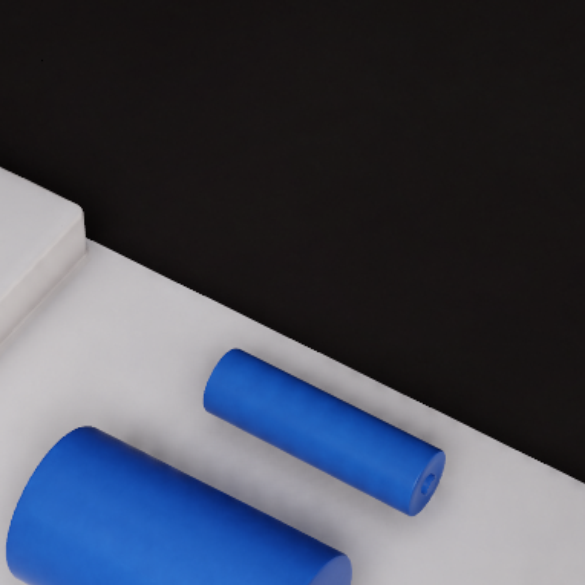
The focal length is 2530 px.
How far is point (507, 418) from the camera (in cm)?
53.1
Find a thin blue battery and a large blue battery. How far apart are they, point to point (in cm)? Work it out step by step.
Thin blue battery: at (282, 405), depth ≈ 51.1 cm
Large blue battery: at (199, 545), depth ≈ 46.6 cm
Offset across the image ≈ 3.2 cm
Depth offset = 51.1 − 46.6 = 4.5 cm
Straight-line distance = √(offset across the image² + depth offset²) = √(3.2² + 4.5²) = 5.5 cm
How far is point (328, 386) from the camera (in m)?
0.531
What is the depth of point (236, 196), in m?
0.576
